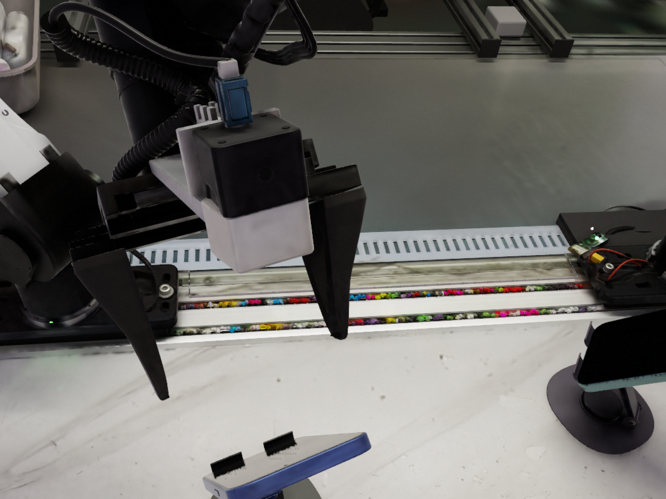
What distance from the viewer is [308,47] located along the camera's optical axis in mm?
228

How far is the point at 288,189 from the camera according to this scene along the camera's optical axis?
20.3 cm

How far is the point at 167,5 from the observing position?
273mm

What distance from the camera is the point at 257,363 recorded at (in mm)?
524

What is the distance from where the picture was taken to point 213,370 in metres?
0.516

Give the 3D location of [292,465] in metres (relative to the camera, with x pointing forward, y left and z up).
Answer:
(0.271, 0.018, -0.097)

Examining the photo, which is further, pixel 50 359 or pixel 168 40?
pixel 50 359

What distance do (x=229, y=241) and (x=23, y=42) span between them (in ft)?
2.407

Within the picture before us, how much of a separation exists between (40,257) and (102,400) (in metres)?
0.132

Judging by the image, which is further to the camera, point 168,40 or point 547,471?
point 547,471

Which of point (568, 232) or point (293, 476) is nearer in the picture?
point (293, 476)

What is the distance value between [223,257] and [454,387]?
361mm

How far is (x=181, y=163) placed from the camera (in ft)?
0.828

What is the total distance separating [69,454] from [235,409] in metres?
0.128

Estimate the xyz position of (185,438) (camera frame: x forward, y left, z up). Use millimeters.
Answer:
(470, 115, -148)

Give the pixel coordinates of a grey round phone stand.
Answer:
[608,423]

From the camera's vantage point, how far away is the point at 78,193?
1.459 ft

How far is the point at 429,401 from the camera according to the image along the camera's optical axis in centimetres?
51.3
